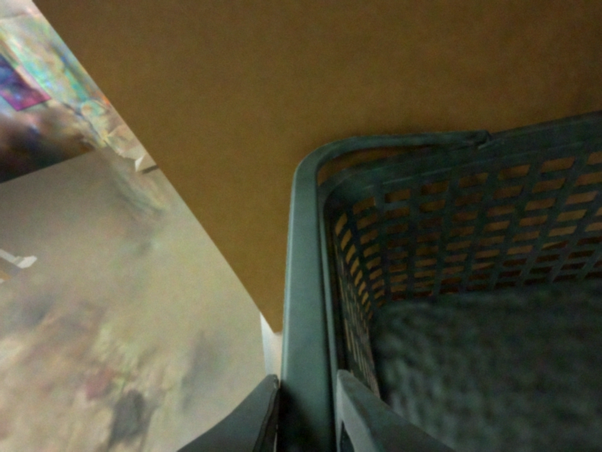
which is nearer, the spot at pixel column 442, row 83 or the dark grey plastic basket at column 505, row 396
Answer: The spot at pixel column 442, row 83, it seems.
Range to the spot at pixel column 428, row 75?
Answer: About 200 mm.
Camera-wise, the spot at pixel column 336, row 55 or the spot at pixel column 380, row 366, which is closer?
Answer: Going with the spot at pixel column 336, row 55.
How much more distant than the spot at pixel column 263, row 390 is the spot at pixel column 359, row 5?
Answer: It's 92 mm farther away.
How far is the spot at pixel column 442, row 83 away from the dark grey plastic basket at column 505, row 396?
Answer: They're about 341 mm apart.
Camera distance of the spot at pixel column 279, row 218?
Answer: About 272 mm from the camera.
Based on this photo, what's the distance between the spot at pixel column 263, row 390 and the spot at pixel column 380, row 366?
Answer: approx 315 mm
